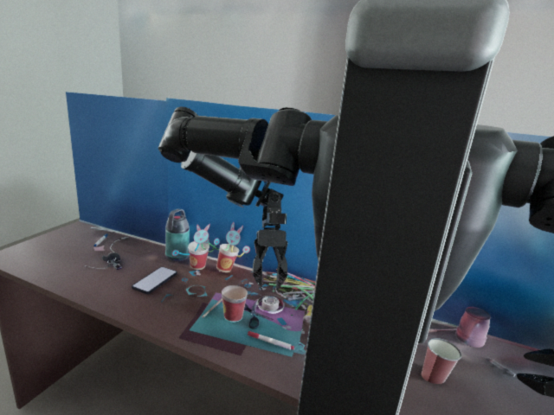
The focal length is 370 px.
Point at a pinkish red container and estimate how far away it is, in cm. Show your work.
Location: (477, 325)
Edges: (467, 345), (479, 308)
Apparent size = √((479 - 467)² + (345 - 308)²) = 39 px
Physical size ≈ 10.8 cm
Depth = focal length × physical size / apparent size = 370 × 10.8 / 39 = 102.5 cm
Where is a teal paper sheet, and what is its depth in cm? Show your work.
Location: (211, 334)
Edges: (194, 317), (300, 338)
Apparent size = √((300 - 194)² + (338 - 317)²) = 108 px
Physical size ≈ 31.2 cm
Depth = focal length × physical size / apparent size = 370 × 31.2 / 108 = 106.9 cm
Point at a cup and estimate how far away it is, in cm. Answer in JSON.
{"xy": [226, 254], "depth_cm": 132.1}
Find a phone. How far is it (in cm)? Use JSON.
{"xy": [152, 280], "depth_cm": 126.8}
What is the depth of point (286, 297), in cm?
122.0
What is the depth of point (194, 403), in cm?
171.0
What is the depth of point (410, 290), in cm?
48.3
